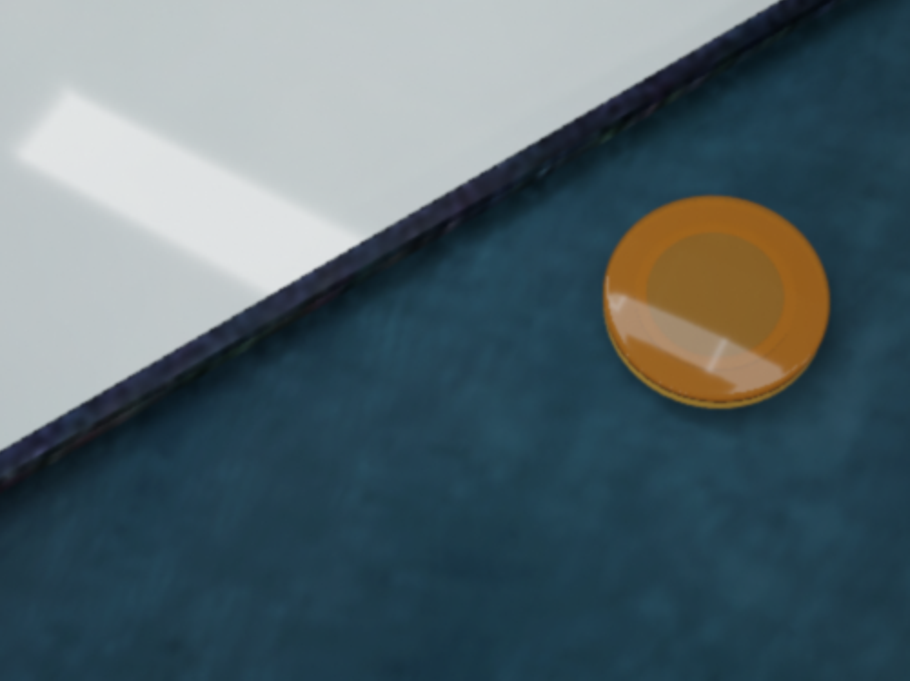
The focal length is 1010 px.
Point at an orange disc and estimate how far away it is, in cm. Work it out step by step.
Location: (676, 305)
Endpoints: (603, 302), (829, 302)
Size in pixels = 829 - 603 = 226 px
Actual size ~ 3.0 cm
Distance = focal length * actual size / size in pixels = 1010 * 3.0 / 226 = 13.4 cm
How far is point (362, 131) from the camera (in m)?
0.160
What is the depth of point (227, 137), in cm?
16.3
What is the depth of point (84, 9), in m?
0.178
